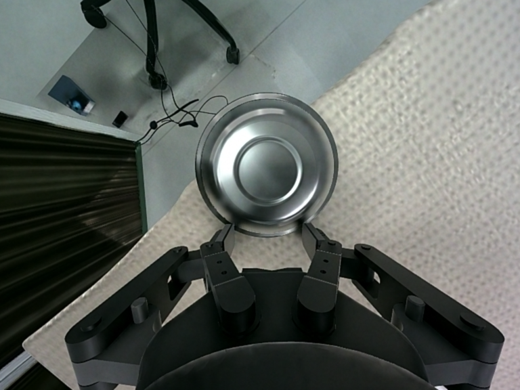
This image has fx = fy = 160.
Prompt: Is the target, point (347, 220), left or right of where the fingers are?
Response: right

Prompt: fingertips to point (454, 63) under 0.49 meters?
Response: Yes

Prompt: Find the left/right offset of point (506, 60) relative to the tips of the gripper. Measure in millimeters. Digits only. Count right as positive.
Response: 190

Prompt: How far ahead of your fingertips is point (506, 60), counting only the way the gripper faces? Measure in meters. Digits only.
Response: 0.010

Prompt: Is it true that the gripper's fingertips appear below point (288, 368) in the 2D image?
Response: No

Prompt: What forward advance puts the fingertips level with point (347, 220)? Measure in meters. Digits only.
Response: 0.007

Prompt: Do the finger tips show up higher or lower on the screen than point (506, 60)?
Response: Lower

